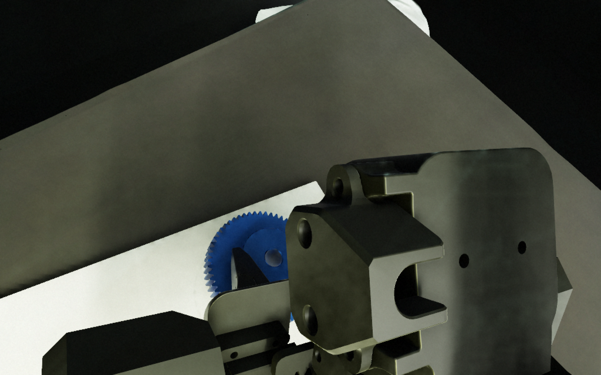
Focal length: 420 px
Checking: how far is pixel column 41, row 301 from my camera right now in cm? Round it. 21cm
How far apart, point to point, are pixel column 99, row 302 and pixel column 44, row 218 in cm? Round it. 6cm
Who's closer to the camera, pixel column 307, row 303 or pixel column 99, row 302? pixel column 307, row 303
